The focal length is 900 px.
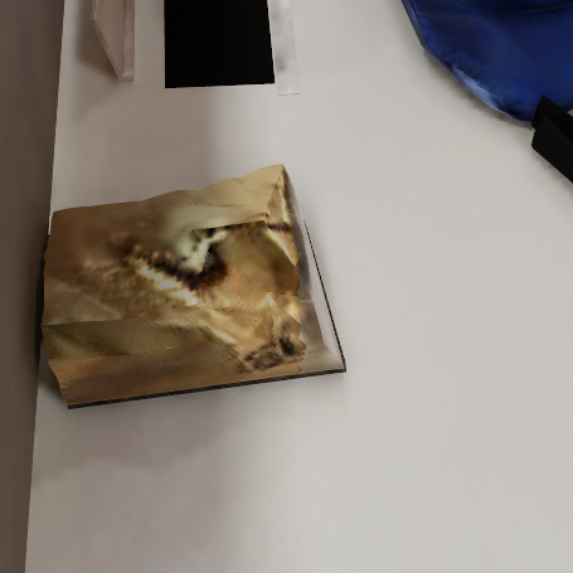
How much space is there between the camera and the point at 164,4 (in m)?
0.610

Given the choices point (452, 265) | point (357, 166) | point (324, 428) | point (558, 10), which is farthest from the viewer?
point (558, 10)

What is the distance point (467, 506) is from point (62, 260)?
0.226m

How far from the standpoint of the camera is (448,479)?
43.4cm

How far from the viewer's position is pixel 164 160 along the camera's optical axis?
539mm

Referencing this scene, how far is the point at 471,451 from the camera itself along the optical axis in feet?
1.452

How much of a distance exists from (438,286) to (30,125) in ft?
0.752

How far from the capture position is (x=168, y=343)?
0.421 meters

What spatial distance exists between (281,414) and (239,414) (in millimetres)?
21

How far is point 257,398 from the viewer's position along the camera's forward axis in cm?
45.6

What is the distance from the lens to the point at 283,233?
0.435 metres

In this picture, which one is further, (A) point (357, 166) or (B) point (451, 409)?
(A) point (357, 166)

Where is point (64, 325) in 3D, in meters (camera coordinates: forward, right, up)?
(0.413, -0.102, -0.018)

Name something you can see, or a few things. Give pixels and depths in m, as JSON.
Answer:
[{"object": "gold patterned bag", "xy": [175, 294], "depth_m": 0.412}]

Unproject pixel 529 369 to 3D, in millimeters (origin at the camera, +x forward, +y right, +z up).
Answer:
(468, 126, -43)

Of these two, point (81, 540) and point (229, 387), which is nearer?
point (81, 540)

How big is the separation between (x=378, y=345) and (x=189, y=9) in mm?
277

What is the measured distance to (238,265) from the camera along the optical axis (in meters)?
0.425
